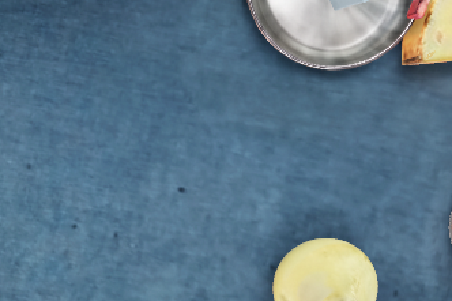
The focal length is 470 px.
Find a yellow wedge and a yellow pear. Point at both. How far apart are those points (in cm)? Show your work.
Yellow wedge: at (447, 33), depth ≈ 33.9 cm
Yellow pear: at (317, 288), depth ≈ 31.6 cm
Difference across the image ≈ 20.5 cm
Depth difference = 33.9 - 31.6 = 2.3 cm
Total distance = sqrt(difference across the image^2 + depth difference^2) = sqrt(20.5^2 + 2.3^2) = 20.6 cm
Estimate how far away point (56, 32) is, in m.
0.357
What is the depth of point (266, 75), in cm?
36.8
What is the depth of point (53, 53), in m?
0.359
